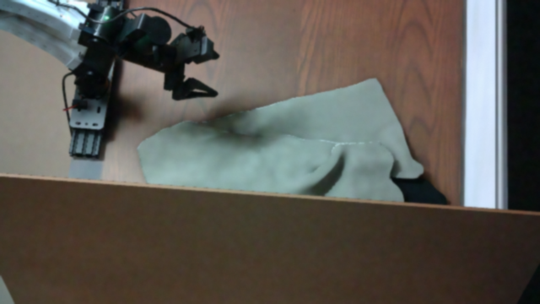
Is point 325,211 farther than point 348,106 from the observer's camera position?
No

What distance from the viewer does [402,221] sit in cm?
169.8

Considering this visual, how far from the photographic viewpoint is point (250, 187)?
8.104 ft

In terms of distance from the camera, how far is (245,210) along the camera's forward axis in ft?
5.59

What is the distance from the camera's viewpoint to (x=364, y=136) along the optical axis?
8.495ft

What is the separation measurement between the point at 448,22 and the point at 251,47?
17.08 inches

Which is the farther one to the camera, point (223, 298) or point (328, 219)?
point (223, 298)

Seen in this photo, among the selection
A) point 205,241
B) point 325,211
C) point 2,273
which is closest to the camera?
point 325,211

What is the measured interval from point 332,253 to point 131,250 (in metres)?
0.30

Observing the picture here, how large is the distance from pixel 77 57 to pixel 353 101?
0.59m

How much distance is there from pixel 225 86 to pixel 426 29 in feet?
1.50

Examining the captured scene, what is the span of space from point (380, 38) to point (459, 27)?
0.574ft

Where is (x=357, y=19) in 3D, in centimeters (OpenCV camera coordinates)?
(19.0, -29.0, 272.4)

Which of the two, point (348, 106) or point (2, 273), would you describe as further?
point (348, 106)

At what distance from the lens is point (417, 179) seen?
8.296 feet

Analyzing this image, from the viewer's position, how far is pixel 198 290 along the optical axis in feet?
6.57

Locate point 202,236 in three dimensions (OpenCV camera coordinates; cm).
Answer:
(-9.8, 12.1, 179.5)

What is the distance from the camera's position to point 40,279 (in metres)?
2.01

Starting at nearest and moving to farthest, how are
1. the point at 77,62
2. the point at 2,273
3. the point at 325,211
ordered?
1. the point at 325,211
2. the point at 2,273
3. the point at 77,62

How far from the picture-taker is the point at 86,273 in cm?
196.6

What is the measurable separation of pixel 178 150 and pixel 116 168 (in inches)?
5.28

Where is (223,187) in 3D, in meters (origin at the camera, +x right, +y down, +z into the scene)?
(-0.093, 0.069, 2.476)

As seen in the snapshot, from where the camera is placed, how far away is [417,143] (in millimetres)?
2586
